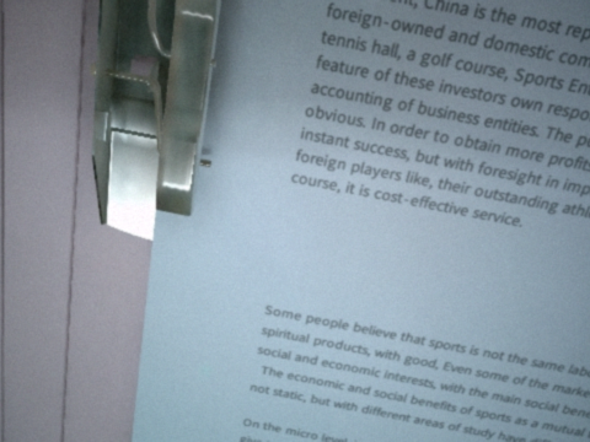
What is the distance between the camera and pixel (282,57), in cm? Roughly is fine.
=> It's 14 centimetres away.
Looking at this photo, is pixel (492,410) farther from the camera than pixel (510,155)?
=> yes
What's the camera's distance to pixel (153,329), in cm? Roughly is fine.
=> Maybe 17 centimetres.
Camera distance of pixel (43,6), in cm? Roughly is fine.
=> It's 14 centimetres away.
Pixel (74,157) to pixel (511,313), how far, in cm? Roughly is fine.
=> Around 12 centimetres, point to point.
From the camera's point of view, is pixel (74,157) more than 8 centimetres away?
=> yes
